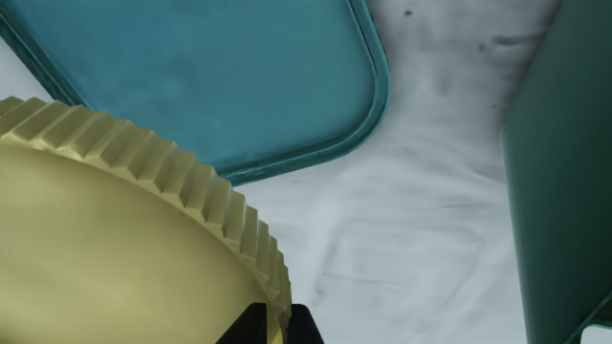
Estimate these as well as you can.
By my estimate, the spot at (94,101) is 30.8cm from the camera.
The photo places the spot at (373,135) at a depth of 30.8cm.
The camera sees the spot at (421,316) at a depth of 41.4cm.
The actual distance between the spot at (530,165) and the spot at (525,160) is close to 0.7cm.
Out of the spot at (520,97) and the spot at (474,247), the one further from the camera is the spot at (474,247).
